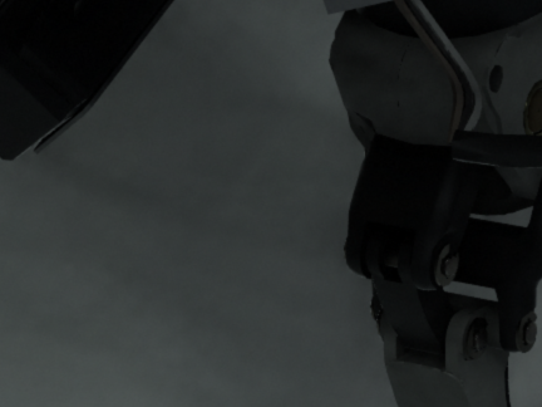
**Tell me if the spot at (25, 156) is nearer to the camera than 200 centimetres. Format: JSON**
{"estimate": true}

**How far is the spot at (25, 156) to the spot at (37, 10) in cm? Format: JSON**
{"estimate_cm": 12.4}

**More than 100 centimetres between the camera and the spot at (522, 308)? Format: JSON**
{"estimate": false}

